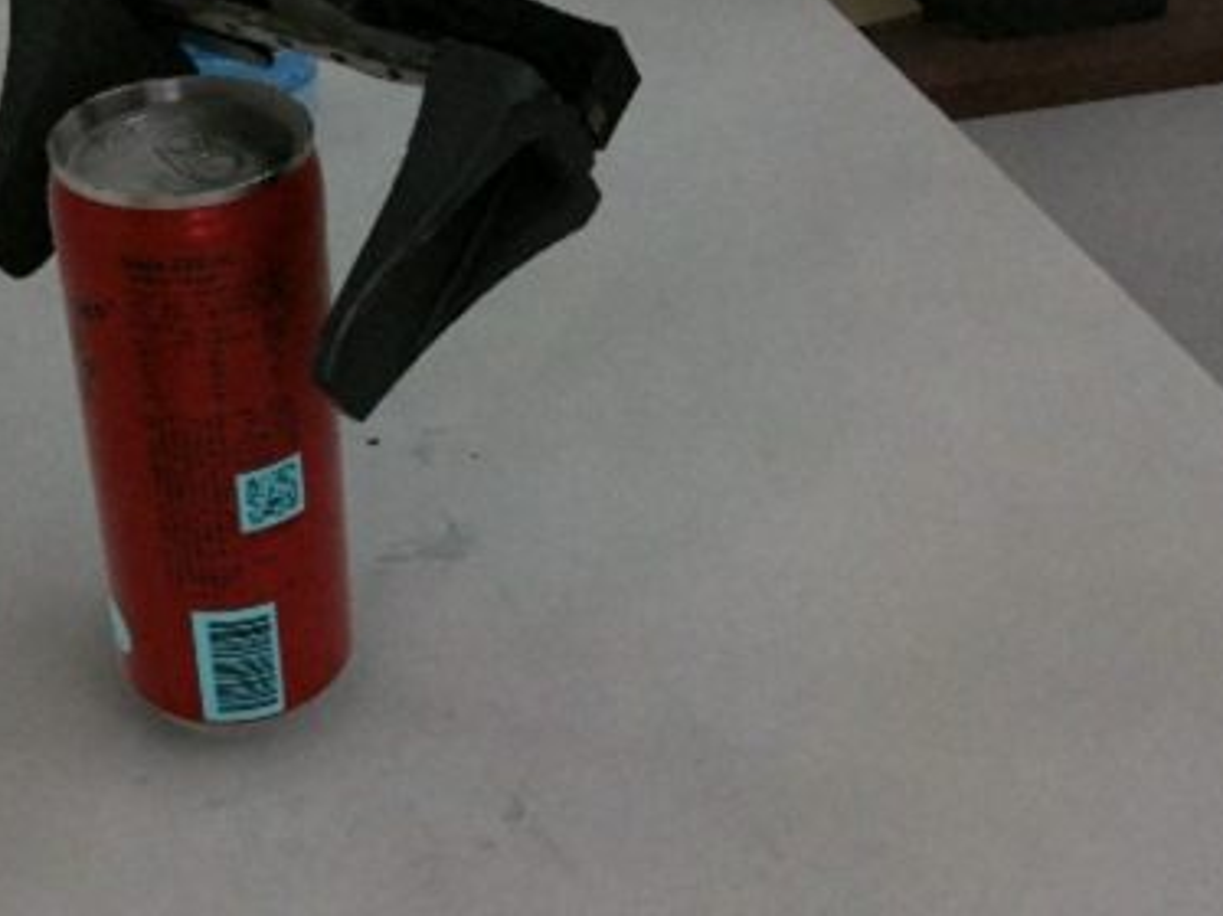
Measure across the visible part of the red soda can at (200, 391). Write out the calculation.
Actual span ≈ 15.1 cm
Opposite edges: (179, 75), (223, 735)
Span in pixels = √((223 − 179)² + (735 − 75)²) = 661 px
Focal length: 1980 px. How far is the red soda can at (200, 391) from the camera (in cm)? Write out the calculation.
Depth = focal length × actual span ÷ span in pixels = 1980 × 15.1 ÷ 661 = 45.2 cm
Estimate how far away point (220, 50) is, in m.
0.468
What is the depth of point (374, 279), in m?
0.387
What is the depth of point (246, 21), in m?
0.443
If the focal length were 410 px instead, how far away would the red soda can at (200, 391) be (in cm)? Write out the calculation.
Depth = focal length × actual span ÷ span in pixels = 410 × 15.1 ÷ 661 = 9.4 cm
